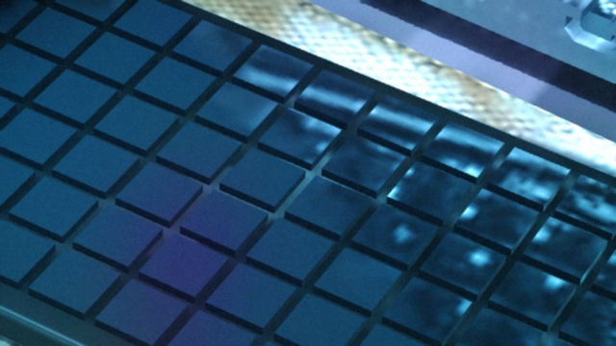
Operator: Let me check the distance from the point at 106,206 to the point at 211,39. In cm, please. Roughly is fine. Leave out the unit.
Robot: 7
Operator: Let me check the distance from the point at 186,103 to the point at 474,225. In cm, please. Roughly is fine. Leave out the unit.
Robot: 8
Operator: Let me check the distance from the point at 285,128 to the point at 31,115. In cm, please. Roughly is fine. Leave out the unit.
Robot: 7
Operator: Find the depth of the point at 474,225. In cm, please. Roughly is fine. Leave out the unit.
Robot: 58
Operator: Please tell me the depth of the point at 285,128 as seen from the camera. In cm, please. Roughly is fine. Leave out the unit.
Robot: 60
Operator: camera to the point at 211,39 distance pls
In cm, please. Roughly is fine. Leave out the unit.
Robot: 63
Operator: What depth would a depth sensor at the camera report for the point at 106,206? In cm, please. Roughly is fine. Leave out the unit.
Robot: 58
